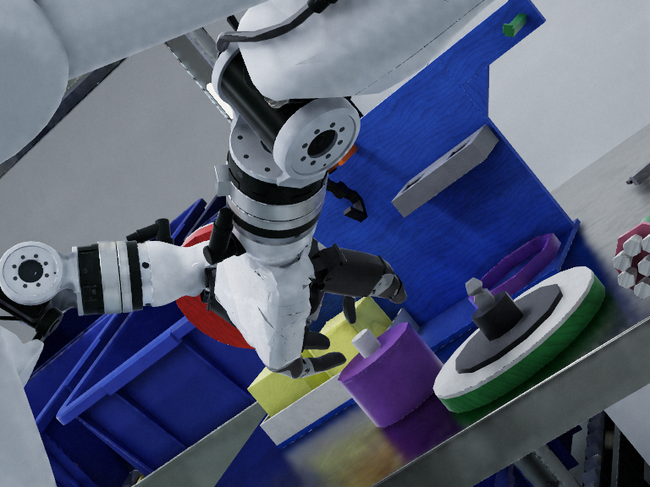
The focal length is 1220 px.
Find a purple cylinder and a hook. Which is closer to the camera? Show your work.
Purple cylinder: pixel (389, 405), depth: about 93.7 cm
Hook: pixel (360, 216), depth: about 107.7 cm
Comparison: 93.7 < 107.7
Closer to the camera: purple cylinder
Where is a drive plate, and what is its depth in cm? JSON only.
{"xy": [493, 318], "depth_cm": 85.3}
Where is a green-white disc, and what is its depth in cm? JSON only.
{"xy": [514, 368], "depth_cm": 80.3}
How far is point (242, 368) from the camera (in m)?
1.485
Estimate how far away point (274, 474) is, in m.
1.078
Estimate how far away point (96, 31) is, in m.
0.386
